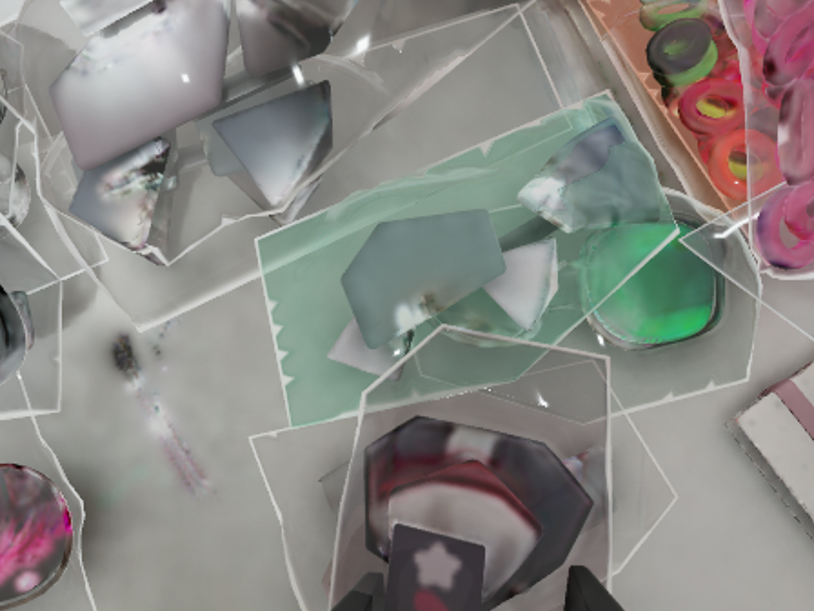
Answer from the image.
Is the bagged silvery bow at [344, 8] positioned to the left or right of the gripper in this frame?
left
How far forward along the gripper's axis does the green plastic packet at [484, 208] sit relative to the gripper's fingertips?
roughly 8.4 cm
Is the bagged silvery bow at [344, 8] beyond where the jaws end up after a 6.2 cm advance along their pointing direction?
yes
